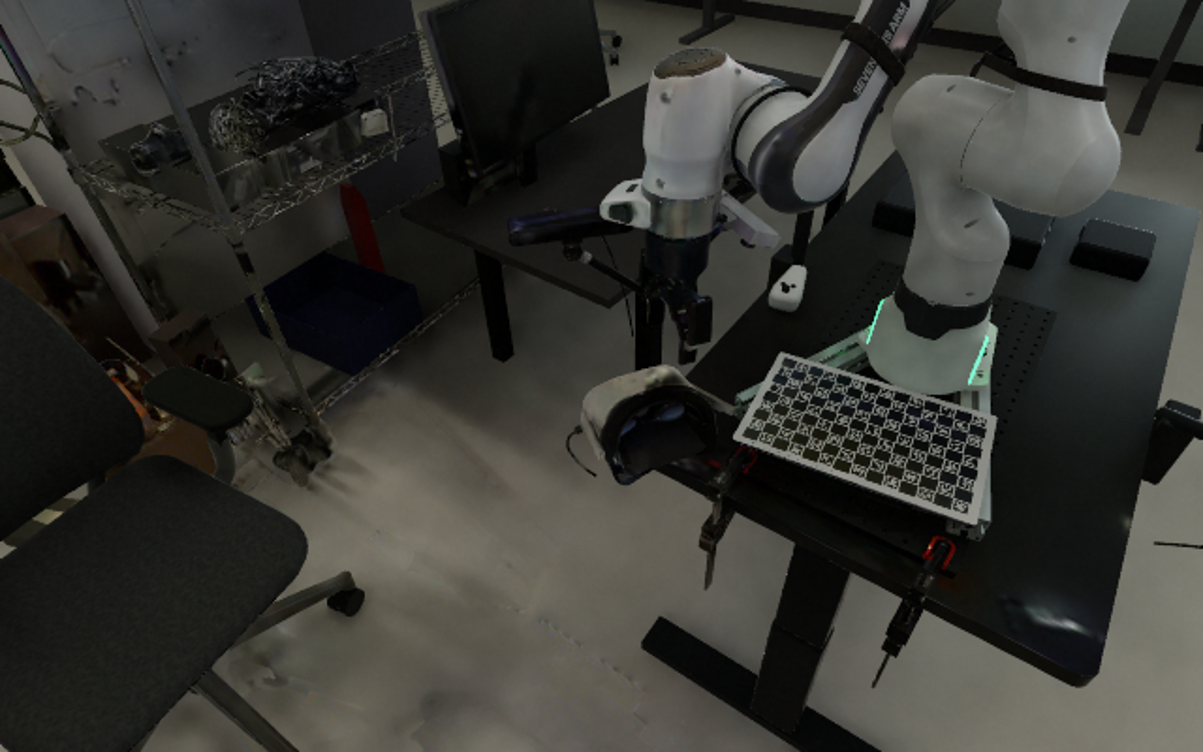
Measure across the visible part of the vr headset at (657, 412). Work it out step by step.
Real size ≈ 13.5 cm
Opposite edges: (640, 370), (676, 460)
Apparent size = √((676 - 640)² + (460 - 370)²) = 97 px
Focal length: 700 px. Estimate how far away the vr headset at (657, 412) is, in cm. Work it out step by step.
Depth = focal length · real size / apparent size = 700 · 13.5 / 97 = 97.4 cm
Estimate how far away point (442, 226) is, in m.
1.72
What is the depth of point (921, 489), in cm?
85.3
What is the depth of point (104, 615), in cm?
116.5
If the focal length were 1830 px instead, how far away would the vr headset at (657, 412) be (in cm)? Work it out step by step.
Depth = focal length · real size / apparent size = 1830 · 13.5 / 97 = 254.7 cm
